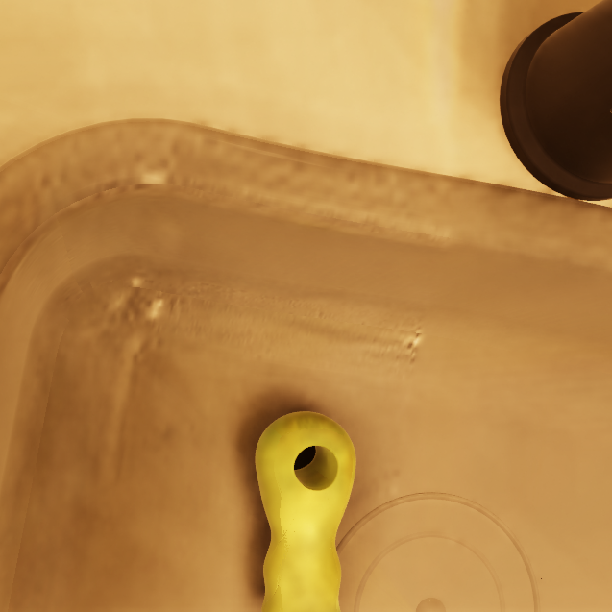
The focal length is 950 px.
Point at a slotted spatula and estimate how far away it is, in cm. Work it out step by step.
Location: (313, 556)
Endpoints: (265, 511), (344, 511)
Apparent size = 344 − 265 = 79 px
Real size ≈ 1.8 cm
Depth = focal length × real size ÷ apparent size = 950 × 1.8 ÷ 79 = 21.6 cm
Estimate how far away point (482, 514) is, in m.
0.24
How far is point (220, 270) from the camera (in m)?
0.21
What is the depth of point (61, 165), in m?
0.16
